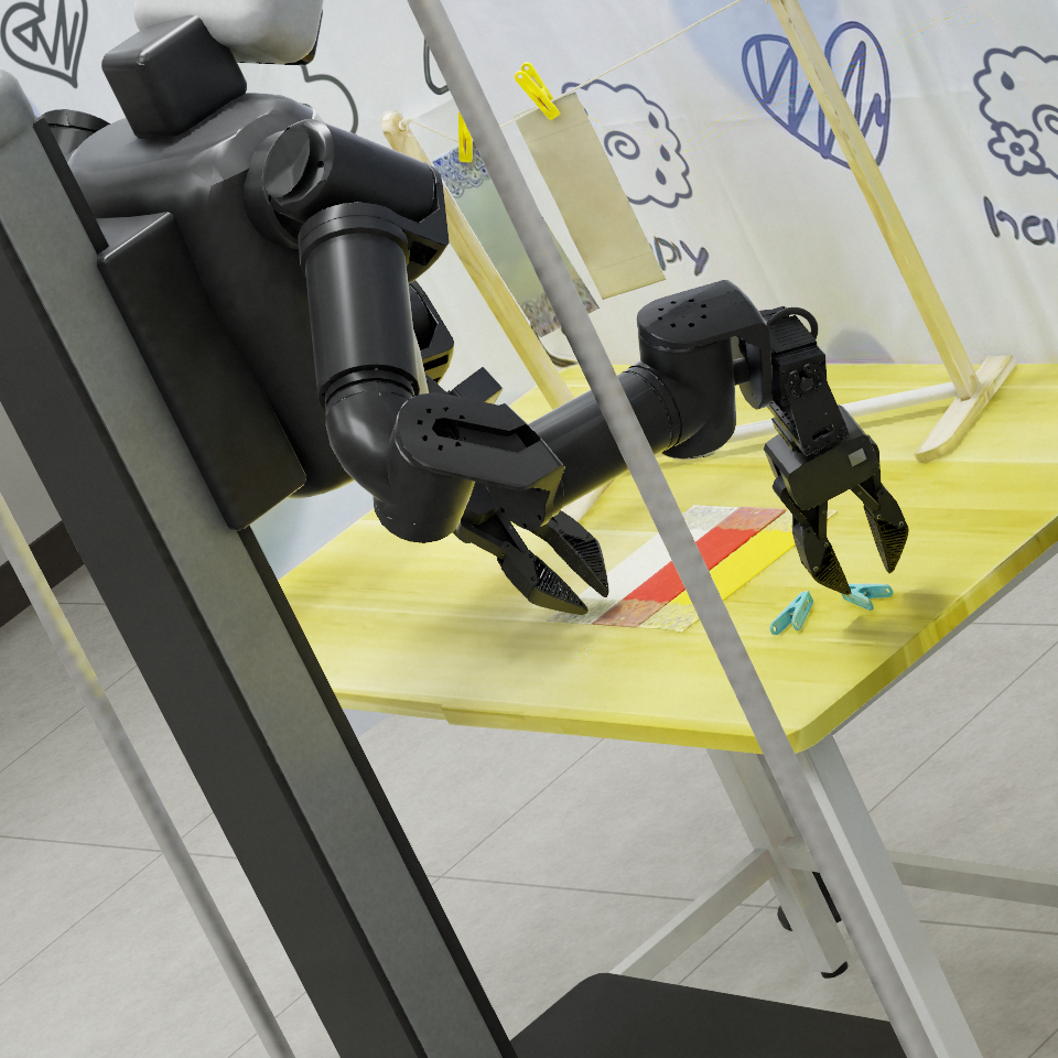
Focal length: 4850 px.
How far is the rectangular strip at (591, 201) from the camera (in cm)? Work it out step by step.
Real size ~ 18.7 cm
Opposite edges: (552, 120), (634, 289)
Size in the image = sqrt((634 - 552)**2 + (289 - 120)**2) = 188 px
Depth = focal length * real size / size in the image = 4850 * 18.7 / 188 = 482.4 cm
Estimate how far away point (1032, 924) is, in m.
5.249
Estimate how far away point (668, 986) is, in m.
4.850
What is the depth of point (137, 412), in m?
4.200
